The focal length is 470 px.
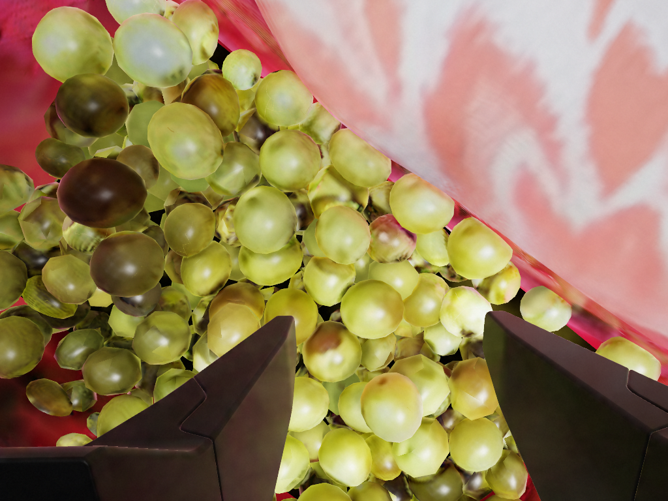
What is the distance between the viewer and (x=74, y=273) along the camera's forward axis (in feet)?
0.767

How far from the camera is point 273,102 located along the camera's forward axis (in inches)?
8.98

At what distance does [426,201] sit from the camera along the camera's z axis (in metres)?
0.226

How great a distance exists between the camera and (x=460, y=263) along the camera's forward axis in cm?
23.3

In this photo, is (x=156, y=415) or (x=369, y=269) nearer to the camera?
(x=156, y=415)

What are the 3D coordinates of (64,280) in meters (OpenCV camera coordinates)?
(-0.133, 0.015, 0.231)

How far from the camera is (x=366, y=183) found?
9.32 inches

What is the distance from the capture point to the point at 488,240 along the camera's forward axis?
226 mm

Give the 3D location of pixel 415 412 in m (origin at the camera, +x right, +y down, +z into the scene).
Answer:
(0.039, 0.078, 0.226)

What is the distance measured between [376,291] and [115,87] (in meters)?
0.159

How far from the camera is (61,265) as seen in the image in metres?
0.233

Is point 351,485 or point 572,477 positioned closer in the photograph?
point 572,477

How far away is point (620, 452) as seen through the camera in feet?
0.204

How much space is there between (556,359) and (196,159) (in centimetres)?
17.5

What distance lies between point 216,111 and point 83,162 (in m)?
0.066
